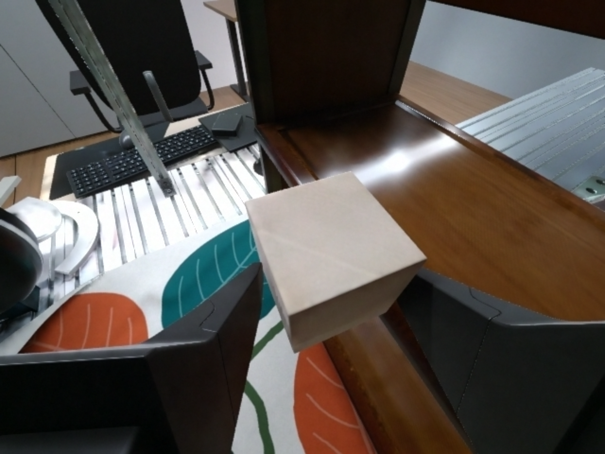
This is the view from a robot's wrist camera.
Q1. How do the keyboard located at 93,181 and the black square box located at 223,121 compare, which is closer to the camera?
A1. The keyboard

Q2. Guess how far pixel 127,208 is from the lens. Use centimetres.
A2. 55.0 cm

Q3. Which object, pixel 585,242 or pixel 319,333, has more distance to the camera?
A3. Pixel 585,242

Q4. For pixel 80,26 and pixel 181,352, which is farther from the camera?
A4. Pixel 80,26

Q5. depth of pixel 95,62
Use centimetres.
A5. 39.1 cm

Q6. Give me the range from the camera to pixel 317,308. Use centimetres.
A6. 7.0 cm

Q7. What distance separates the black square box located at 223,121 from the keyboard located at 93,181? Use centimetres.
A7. 37.8 cm

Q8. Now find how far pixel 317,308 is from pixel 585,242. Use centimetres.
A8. 20.7 cm

